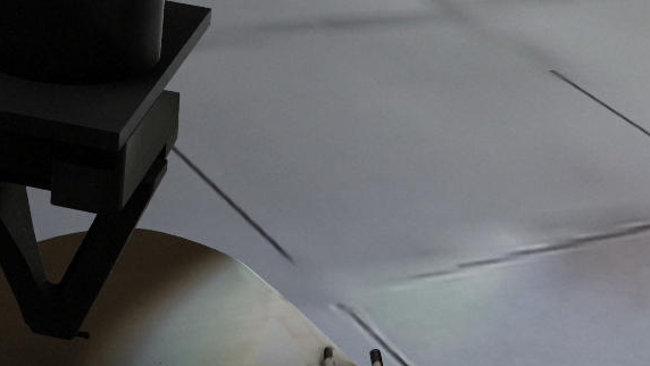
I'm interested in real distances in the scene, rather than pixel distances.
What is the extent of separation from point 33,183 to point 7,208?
0.69 inches

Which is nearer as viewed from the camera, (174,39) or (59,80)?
(59,80)

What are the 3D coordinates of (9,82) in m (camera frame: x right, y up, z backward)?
(-0.090, 0.029, -0.494)

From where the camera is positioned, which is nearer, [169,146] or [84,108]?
[84,108]

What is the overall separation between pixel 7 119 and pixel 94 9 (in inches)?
1.59

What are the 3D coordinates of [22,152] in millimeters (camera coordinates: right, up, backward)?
(-90, 9, -513)

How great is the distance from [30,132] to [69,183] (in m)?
0.019

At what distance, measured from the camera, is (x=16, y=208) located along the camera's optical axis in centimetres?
54.6

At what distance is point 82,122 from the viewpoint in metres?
0.476

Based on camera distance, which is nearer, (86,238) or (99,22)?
(99,22)

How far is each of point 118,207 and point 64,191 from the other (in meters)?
0.016

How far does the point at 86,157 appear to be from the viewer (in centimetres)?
48.5

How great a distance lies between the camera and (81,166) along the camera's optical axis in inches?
19.01

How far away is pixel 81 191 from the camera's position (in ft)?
1.595

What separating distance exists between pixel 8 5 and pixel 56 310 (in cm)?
11.4

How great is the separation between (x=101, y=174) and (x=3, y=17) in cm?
5.4

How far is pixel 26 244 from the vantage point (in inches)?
21.63

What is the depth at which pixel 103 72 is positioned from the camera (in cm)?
49.9

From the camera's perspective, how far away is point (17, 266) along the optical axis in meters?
0.549

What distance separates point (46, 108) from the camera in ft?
1.579

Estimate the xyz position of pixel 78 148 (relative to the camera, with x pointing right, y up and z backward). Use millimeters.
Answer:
(-68, 10, -480)
